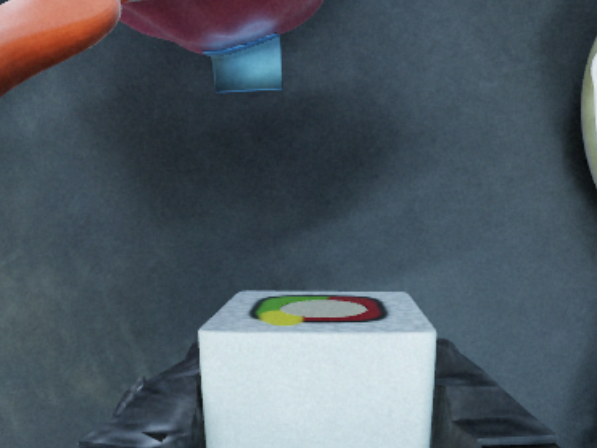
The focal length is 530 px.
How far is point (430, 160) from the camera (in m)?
0.19
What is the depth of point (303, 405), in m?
0.08
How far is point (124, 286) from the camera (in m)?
0.19
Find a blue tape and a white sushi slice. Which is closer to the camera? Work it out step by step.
Blue tape: pixel (234, 68), depth ~ 18.1 cm
White sushi slice: pixel (263, 363), depth ~ 7.8 cm
Comparison: 7.8 < 18.1
Answer: white sushi slice
